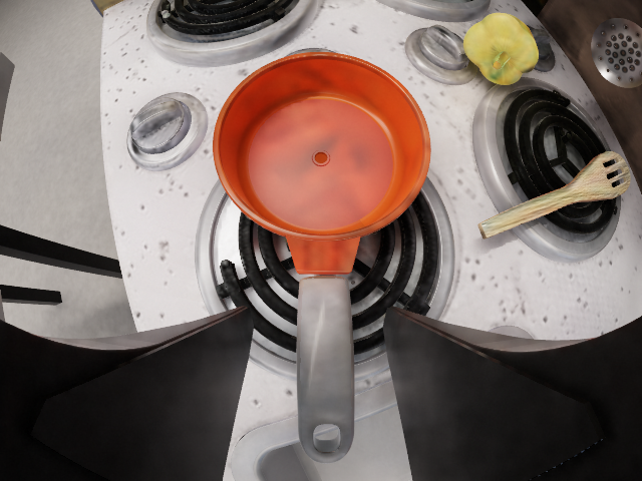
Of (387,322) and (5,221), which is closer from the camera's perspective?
(387,322)

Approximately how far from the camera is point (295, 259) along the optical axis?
0.11 m

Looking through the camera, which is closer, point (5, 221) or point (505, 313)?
point (505, 313)

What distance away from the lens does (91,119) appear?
0.83 metres

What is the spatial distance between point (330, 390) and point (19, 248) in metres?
0.56

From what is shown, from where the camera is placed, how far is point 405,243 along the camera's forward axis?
147 millimetres

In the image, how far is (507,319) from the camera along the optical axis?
6.30 inches

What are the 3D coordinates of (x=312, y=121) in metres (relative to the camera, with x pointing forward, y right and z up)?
(0.154, -0.004, 0.059)

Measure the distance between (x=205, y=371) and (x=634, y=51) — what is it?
10.49 inches

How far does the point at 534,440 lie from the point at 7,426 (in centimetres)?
5.7

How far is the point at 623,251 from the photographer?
171 millimetres

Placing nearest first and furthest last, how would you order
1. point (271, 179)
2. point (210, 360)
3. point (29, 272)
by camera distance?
point (210, 360)
point (271, 179)
point (29, 272)

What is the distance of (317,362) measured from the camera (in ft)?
0.32

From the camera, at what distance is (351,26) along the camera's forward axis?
195mm

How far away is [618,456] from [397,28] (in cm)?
25.2

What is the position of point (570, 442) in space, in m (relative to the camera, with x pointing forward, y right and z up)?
(0.022, 0.026, -0.021)

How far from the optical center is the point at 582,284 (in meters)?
0.17
